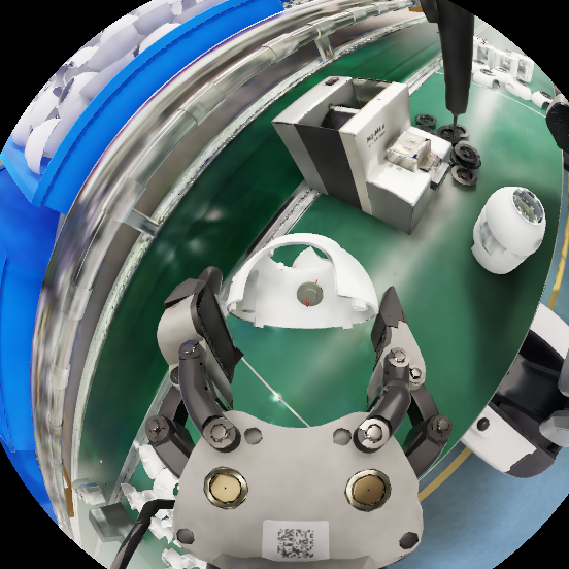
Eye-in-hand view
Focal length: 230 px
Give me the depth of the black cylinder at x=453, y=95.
About 13.7 cm
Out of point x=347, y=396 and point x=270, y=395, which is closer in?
Point x=347, y=396
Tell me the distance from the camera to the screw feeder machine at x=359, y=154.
About 18.4 cm
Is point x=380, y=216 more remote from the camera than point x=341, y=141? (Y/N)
Y
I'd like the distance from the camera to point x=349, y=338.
About 25.2 cm
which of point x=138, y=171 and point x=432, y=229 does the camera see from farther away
Point x=432, y=229
